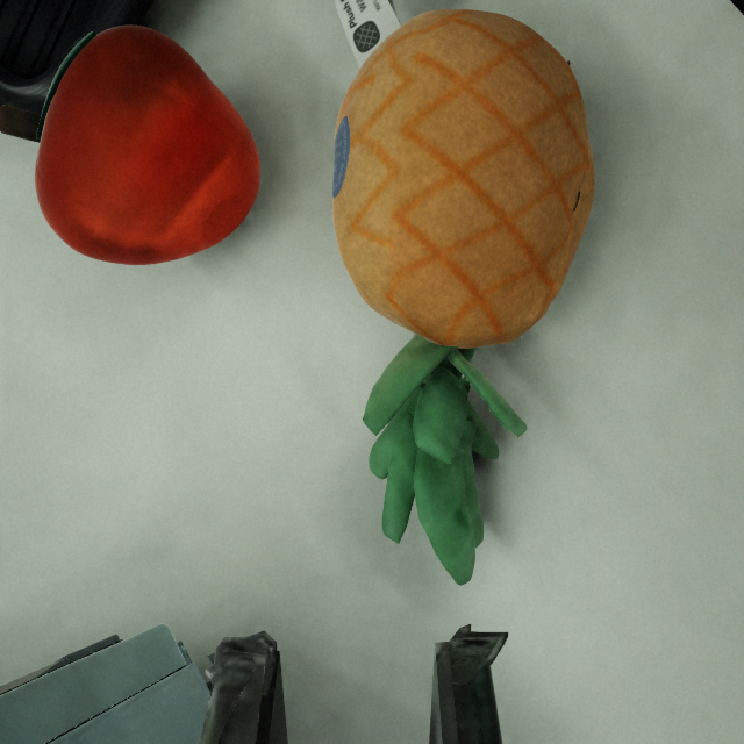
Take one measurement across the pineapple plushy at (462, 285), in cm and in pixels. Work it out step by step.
True size ~ 17.5 cm
Opposite edges: (461, 585), (464, 9)
Apparent size = sqrt((464 - 461)**2 + (585 - 9)**2) = 576 px
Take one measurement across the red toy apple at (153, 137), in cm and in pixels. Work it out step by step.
True size ~ 7.5 cm
Opposite edges: (49, 225), (216, 86)
Apparent size = sqrt((216 - 49)**2 + (225 - 86)**2) = 217 px
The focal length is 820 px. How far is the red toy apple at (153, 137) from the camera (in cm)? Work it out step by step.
Depth = focal length * true size / apparent size = 820 * 7.5 / 217 = 28.3 cm
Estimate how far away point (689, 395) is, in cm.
27.4
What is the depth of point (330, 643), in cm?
31.3
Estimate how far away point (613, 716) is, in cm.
27.9
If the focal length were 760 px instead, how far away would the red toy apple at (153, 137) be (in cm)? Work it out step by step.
Depth = focal length * true size / apparent size = 760 * 7.5 / 217 = 26.3 cm
